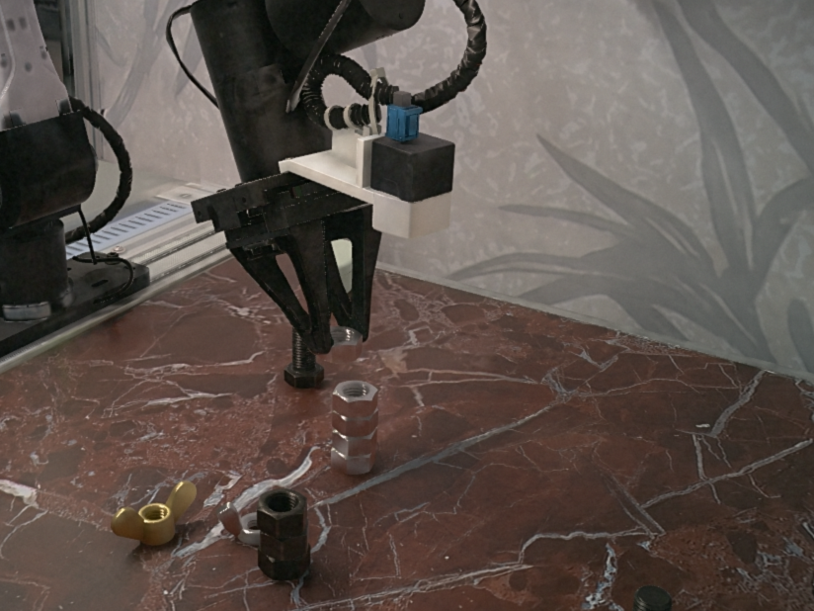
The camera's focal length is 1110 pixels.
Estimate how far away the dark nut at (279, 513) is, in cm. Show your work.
True size ≈ 2.4 cm
Endpoints: (257, 513), (306, 513)
Apparent size = 306 − 257 = 49 px
Distance = focal length × true size ÷ apparent size = 1110 × 2.4 ÷ 49 = 54.4 cm
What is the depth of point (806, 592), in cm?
54.7
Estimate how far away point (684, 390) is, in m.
0.73
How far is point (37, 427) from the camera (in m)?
0.69
